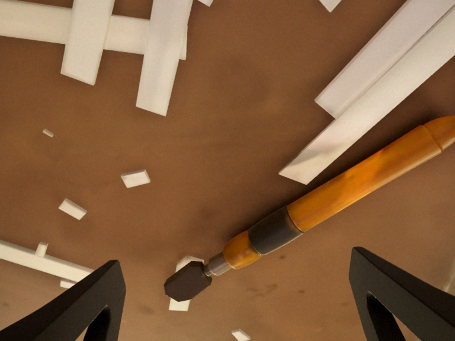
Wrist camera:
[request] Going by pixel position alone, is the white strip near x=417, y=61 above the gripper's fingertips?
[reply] Yes.
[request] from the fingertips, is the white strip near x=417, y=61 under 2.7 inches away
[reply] No
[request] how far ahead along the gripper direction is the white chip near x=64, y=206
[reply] To be level with the white chip near x=64, y=206, the gripper must still advance 2.1 inches.
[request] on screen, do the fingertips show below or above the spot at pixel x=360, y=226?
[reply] In the image, the fingertips are below the spot at pixel x=360, y=226.
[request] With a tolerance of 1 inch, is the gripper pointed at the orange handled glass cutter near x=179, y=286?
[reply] No
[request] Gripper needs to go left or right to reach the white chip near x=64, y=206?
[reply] With respect to the fingers, the white chip near x=64, y=206 is located on the left.
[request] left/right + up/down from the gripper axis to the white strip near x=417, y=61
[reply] To center the white strip near x=417, y=61 on the tool axis, the gripper moves 2.6 inches right and 2.5 inches up.
